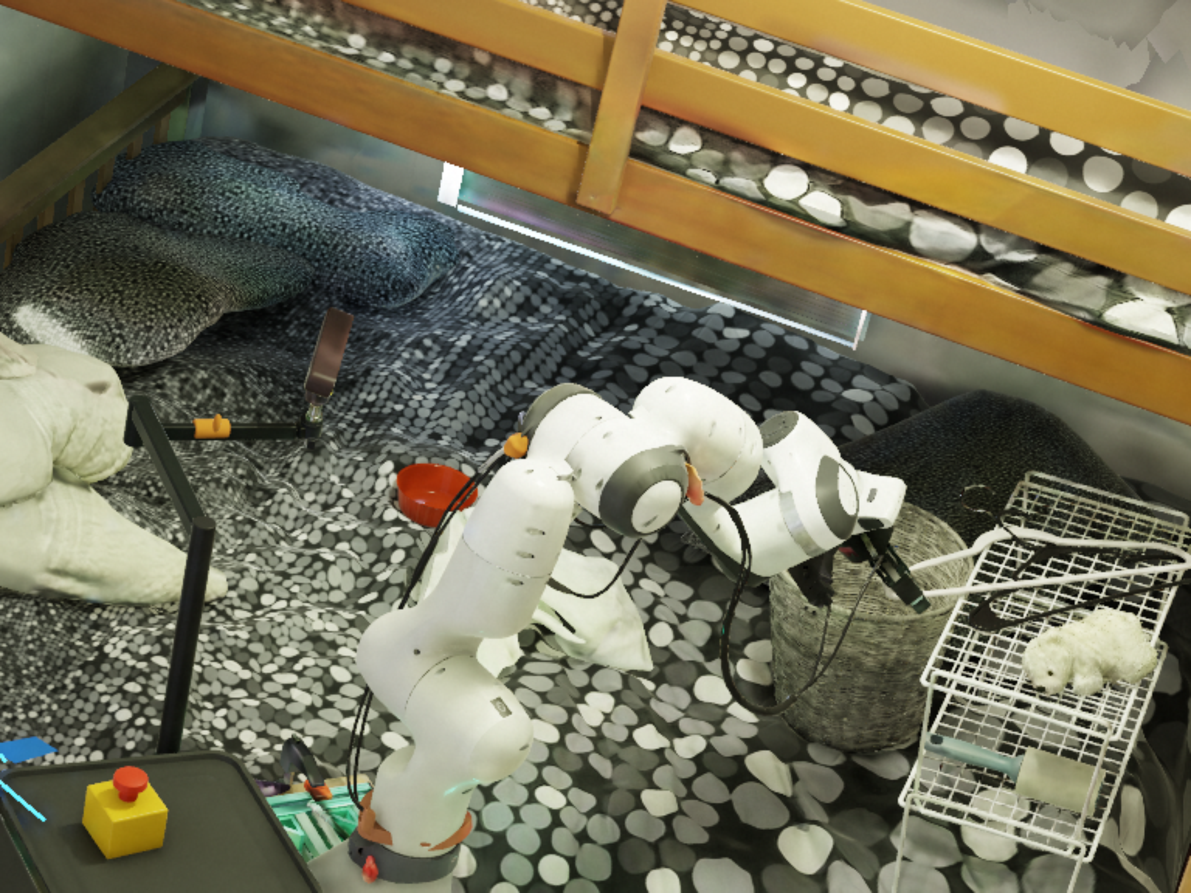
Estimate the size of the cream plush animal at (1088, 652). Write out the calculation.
True size ~ 17.1 cm
Edges: (1023, 669), (1150, 638)
Size in pixels = sqrt((1150 - 1023)**2 + (669 - 638)**2) = 131 px
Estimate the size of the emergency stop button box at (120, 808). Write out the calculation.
True size ~ 8.9 cm
Edges: (106, 781), (144, 851)
Size in pixels = sqrt((144 - 106)**2 + (851 - 781)**2) = 80 px
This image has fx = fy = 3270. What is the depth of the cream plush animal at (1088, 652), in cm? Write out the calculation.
Distance from the camera = focal length * true size / size in pixels = 3270 * 17.1 / 131 = 426.8 cm
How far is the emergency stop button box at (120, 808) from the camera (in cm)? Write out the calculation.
Distance from the camera = focal length * true size / size in pixels = 3270 * 8.9 / 80 = 363.8 cm
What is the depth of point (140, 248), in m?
4.97
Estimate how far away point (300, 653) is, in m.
4.39
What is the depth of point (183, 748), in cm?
420.8
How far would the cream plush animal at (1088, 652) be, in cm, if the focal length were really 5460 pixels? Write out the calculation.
Distance from the camera = focal length * true size / size in pixels = 5460 * 17.1 / 131 = 712.7 cm
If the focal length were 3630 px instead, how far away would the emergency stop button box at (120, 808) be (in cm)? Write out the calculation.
Distance from the camera = focal length * true size / size in pixels = 3630 * 8.9 / 80 = 403.8 cm
